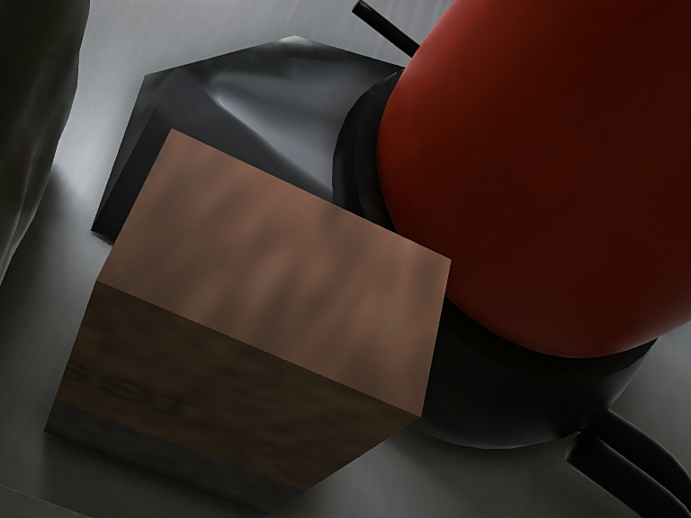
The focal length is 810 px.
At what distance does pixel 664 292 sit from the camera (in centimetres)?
18.3

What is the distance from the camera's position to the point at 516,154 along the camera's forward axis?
0.571ft

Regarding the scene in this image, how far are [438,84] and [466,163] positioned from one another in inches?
0.85

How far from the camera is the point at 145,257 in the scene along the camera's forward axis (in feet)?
0.444

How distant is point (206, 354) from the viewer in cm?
14.3

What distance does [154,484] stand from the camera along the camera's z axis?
7.98 inches

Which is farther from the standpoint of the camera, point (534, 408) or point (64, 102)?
point (534, 408)

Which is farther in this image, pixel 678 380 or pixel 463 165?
pixel 678 380

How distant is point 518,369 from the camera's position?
216 millimetres

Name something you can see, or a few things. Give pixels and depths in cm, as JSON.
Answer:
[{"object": "small brown box", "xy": [264, 379], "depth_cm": 14.5}]

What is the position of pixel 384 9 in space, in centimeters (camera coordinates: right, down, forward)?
(1.6, -10.0, 32.5)

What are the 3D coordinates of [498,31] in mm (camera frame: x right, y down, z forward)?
(33, -49, 174)

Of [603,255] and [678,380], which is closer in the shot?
[603,255]

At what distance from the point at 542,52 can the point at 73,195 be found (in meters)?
0.137

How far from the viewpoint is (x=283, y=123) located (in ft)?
0.777

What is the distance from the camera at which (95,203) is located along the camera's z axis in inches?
9.15

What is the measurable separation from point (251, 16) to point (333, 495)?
0.561ft

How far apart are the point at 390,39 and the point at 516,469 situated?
0.154m
